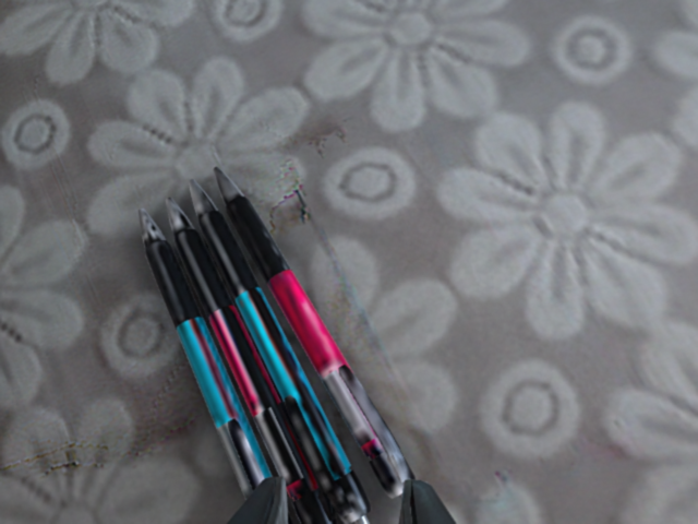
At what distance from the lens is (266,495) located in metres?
0.09

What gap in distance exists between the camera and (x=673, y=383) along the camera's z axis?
201 millimetres

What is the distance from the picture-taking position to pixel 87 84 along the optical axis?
0.820 feet

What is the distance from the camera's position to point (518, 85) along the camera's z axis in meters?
0.23

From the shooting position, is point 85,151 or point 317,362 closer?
point 317,362

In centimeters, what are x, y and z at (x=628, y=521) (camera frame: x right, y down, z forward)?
(8.9, 8.2, 19.1)

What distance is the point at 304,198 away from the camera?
0.23 meters

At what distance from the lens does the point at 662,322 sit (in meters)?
0.21

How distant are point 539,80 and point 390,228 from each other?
0.08 m

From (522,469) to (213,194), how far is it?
14.9cm

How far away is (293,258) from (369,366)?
0.05 metres

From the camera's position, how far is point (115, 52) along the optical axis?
0.830 feet

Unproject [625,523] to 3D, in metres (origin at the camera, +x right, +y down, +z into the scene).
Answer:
(0.088, 0.083, 0.191)

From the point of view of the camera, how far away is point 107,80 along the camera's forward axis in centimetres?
25.0

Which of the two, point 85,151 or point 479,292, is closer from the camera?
point 479,292

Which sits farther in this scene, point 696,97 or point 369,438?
point 696,97

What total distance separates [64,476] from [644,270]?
0.21 metres
